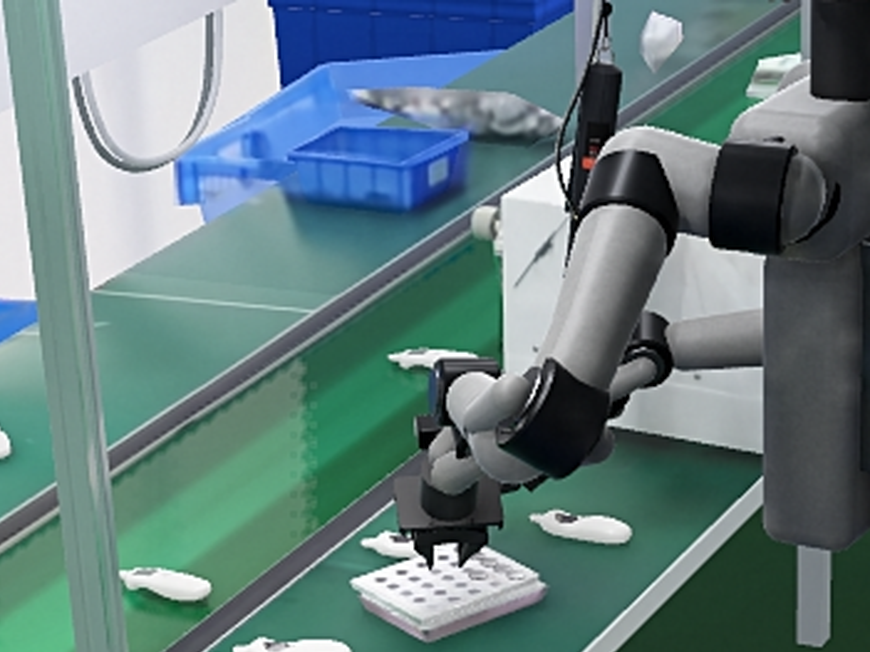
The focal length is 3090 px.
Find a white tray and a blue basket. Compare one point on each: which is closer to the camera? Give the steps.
White tray: pixel (447, 596), depth: about 311.0 cm
Blue basket: pixel (382, 169), depth: about 434.9 cm
Compare the depths: 311.0 < 434.9
Answer: white tray
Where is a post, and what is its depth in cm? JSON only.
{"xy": [58, 179], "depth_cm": 273.2}
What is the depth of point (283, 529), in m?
3.40
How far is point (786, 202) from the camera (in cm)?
263.2
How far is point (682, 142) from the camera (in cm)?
267.0
